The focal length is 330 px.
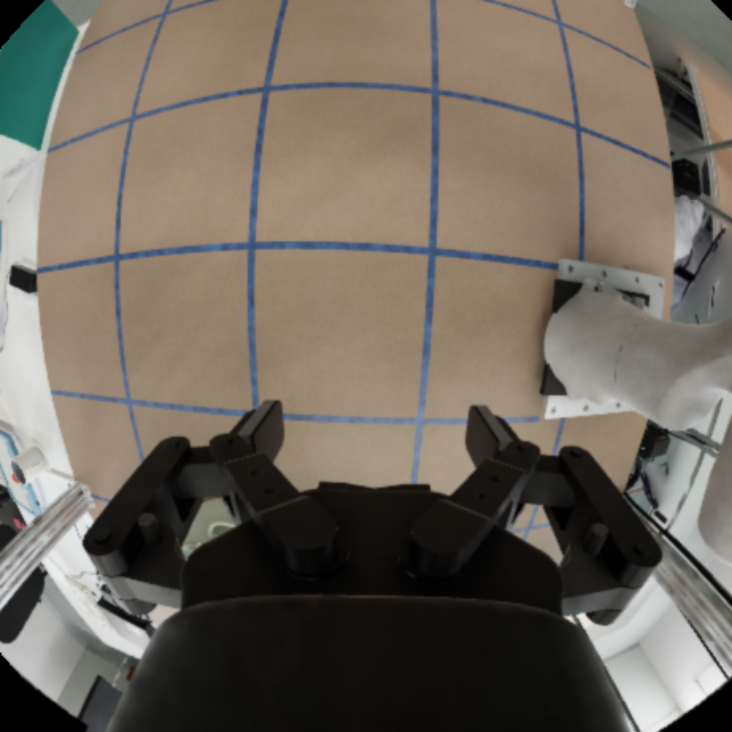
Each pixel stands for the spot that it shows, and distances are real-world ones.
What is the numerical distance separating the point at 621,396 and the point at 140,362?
0.661 m

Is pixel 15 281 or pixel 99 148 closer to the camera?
pixel 99 148

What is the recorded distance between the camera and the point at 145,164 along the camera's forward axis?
36.4 centimetres

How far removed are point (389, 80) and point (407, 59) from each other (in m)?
0.050

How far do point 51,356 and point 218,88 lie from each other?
0.562 meters

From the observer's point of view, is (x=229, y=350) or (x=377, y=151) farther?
(x=229, y=350)

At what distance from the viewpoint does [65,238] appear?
0.386 metres

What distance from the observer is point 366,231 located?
40.5cm

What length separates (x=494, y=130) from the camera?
0.363 meters

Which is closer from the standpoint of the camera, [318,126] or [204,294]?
[318,126]

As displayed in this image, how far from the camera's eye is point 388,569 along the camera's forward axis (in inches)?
2.32

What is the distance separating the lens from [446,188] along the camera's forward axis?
389mm

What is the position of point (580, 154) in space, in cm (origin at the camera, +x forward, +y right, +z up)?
(36.7, 33.2, 32.6)

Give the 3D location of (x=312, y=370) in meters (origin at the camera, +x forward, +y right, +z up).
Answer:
(0.454, -0.074, -0.007)

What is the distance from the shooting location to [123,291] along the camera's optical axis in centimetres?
41.6

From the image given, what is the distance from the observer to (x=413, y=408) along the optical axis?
18.58 inches

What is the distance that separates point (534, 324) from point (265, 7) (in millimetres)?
677
